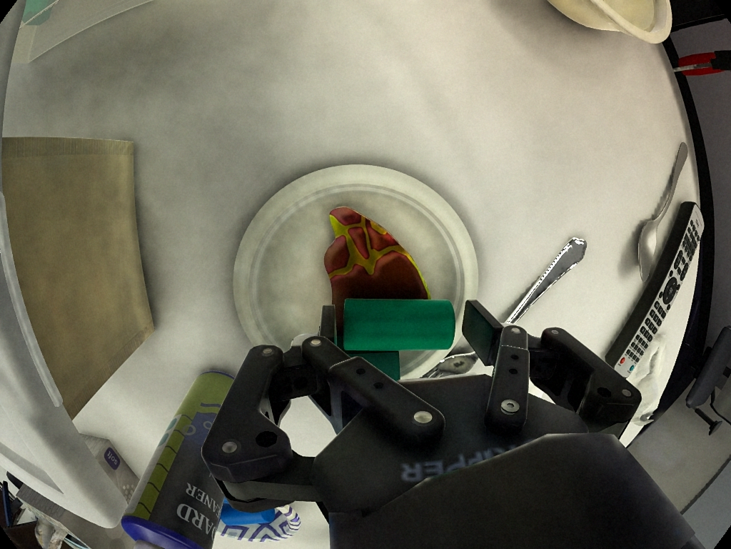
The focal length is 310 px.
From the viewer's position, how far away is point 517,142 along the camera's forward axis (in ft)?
0.571

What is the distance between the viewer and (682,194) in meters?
0.195

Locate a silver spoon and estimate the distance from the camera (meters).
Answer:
[648,246], 0.205 meters

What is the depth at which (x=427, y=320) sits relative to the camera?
6.24 inches

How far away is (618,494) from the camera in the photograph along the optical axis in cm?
2.5

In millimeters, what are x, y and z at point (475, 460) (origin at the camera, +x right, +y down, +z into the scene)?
(27, 46, 63)

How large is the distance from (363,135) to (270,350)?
13.0cm

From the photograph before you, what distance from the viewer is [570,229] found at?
19.6cm

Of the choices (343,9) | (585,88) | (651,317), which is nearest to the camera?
(343,9)

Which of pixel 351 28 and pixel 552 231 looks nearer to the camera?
pixel 351 28

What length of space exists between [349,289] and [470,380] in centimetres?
10.0

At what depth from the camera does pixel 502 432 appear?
69mm

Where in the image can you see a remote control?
[666, 284]

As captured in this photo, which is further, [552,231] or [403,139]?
[552,231]

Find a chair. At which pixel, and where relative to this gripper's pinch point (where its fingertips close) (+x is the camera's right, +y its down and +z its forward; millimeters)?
[687,399], offset (1697, 642, 693)

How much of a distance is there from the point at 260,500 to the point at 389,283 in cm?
13.5

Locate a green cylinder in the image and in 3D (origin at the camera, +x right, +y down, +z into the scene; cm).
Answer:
[431,318], at (3.5, 2.3, 15.9)

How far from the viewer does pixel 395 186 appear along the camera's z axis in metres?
0.162

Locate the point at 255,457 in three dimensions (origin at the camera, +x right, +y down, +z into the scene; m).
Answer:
(-0.027, 0.044, 0.062)

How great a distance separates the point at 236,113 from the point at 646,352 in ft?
1.527

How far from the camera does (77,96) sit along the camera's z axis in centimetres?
13.0
